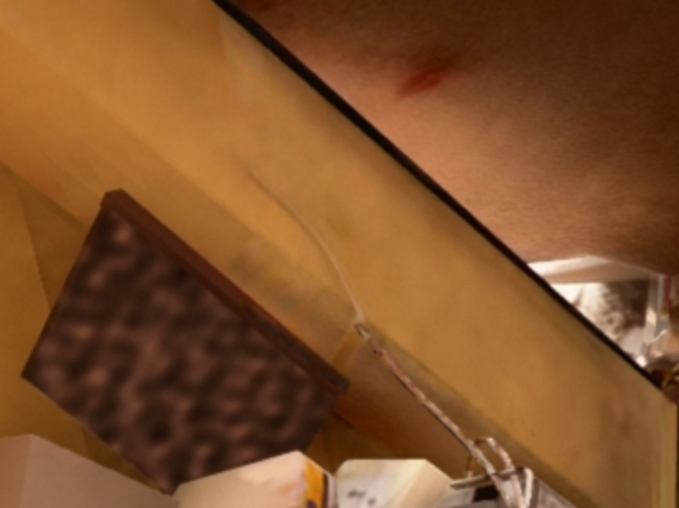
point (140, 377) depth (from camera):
253 cm
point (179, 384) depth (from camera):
256 cm
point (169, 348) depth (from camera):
254 cm
